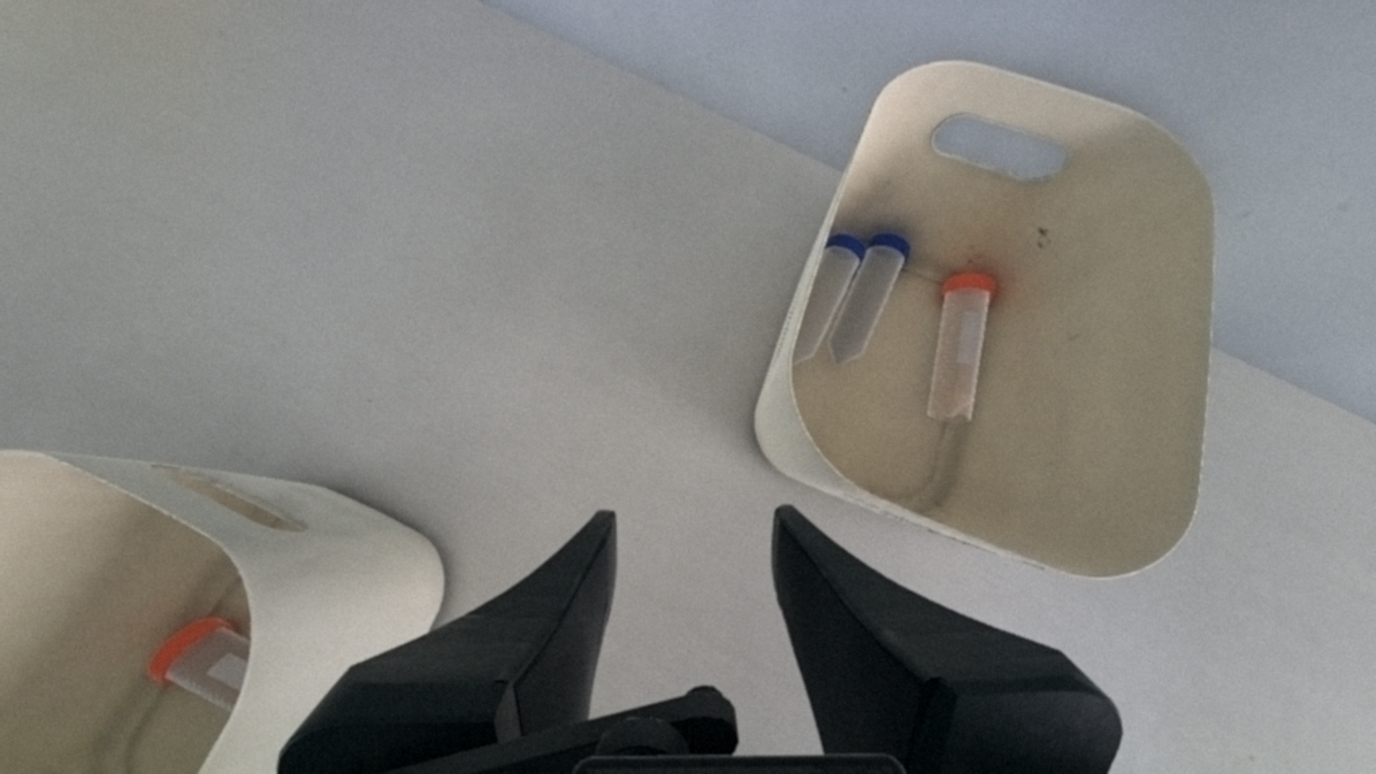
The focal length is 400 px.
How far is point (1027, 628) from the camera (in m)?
0.283
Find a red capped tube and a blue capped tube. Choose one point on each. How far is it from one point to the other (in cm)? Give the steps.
Red capped tube: at (957, 332), depth: about 30.7 cm
Blue capped tube: at (879, 269), depth: about 31.5 cm
Offset in the image plane: about 7.6 cm
Depth offset = 31.5 - 30.7 = 0.8 cm
Distance = sqrt(offset in the image plane^2 + depth offset^2) = sqrt(7.6^2 + 0.8^2) = 7.6 cm
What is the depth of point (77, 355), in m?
0.323
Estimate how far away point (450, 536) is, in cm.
29.3
